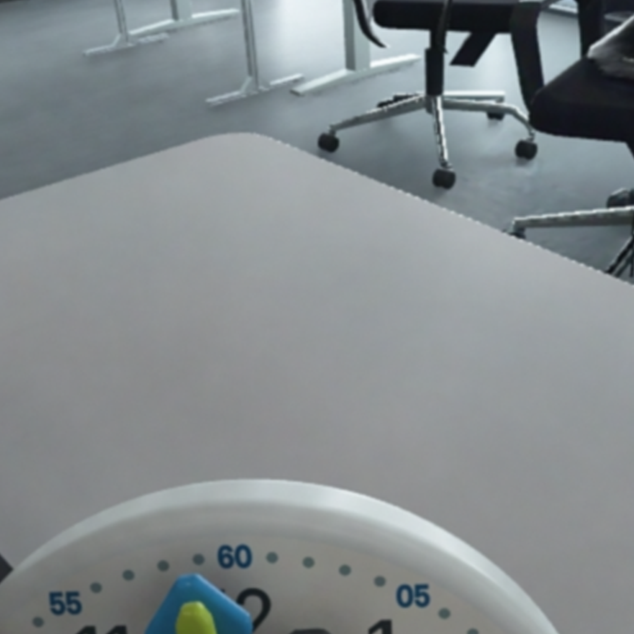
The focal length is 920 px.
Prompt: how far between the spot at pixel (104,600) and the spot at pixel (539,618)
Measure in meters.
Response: 0.05

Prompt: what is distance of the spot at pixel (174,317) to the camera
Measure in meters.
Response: 0.54

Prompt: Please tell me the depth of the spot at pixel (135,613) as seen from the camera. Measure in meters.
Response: 0.11

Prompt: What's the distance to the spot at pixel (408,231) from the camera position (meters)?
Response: 0.62

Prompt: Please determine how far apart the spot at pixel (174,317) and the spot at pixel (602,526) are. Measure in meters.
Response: 0.27

